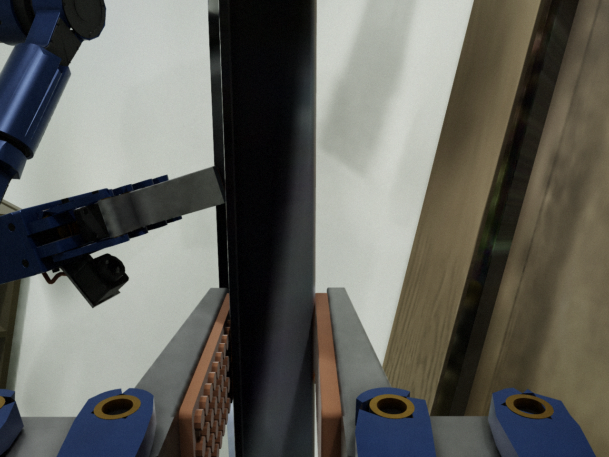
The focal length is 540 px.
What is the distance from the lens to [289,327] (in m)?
0.121

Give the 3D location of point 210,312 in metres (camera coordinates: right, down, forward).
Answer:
(-0.020, 0.018, 0.117)

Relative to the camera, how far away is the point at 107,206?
30.7cm

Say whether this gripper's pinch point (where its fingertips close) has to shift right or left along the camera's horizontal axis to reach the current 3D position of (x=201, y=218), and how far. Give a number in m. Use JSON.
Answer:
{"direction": "left", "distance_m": 0.168}

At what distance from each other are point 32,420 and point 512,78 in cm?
61.3

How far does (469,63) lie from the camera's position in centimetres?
62.3

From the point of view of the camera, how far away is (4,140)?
52.7 cm

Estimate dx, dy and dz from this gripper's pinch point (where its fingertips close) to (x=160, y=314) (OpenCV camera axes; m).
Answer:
(-0.256, 0.131, 0.855)

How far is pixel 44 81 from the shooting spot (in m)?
0.551

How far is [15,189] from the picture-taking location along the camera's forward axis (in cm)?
133.1

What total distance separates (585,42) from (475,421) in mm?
677

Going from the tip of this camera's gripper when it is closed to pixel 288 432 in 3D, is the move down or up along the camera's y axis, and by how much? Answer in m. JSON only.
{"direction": "down", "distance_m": 0.022}

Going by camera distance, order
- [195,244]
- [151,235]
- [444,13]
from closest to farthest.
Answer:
1. [444,13]
2. [195,244]
3. [151,235]

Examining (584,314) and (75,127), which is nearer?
(584,314)

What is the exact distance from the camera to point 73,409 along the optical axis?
1161 mm

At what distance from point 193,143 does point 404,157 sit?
40.8cm

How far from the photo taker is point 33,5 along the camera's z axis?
58.7 cm

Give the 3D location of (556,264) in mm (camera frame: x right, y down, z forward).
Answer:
(303, 43, 650)

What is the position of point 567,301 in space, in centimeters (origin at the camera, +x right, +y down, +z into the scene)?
(31.3, 8.6, 64.4)

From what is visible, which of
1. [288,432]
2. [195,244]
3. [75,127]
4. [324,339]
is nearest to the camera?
[324,339]

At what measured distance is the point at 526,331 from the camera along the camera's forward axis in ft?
2.193

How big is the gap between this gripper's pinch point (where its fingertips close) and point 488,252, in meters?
0.534

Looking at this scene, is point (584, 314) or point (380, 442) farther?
point (584, 314)

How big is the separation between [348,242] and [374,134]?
0.495 feet

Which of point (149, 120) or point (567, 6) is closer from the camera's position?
point (567, 6)

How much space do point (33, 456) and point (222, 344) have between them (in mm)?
42

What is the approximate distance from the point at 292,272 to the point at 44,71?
53.5cm
